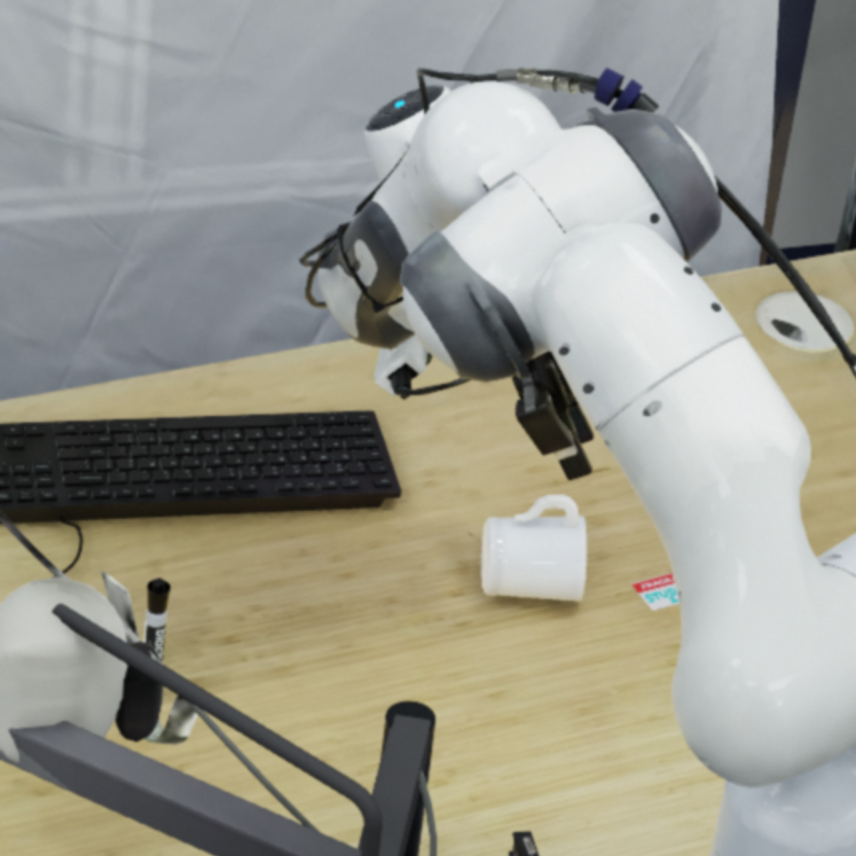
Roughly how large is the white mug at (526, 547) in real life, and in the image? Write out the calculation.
Real size ≈ 9.2 cm
Edges: (481, 547), (586, 547)
Size in the image = 586 - 481 = 105 px
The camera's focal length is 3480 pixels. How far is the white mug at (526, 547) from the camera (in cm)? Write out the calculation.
Distance from the camera = focal length × real size / size in the image = 3480 × 9.2 / 105 = 304.9 cm
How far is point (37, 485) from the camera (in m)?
2.953
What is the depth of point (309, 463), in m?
3.034
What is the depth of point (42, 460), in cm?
298.8
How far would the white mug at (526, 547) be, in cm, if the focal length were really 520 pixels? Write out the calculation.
Distance from the camera = focal length × real size / size in the image = 520 × 9.2 / 105 = 45.6 cm
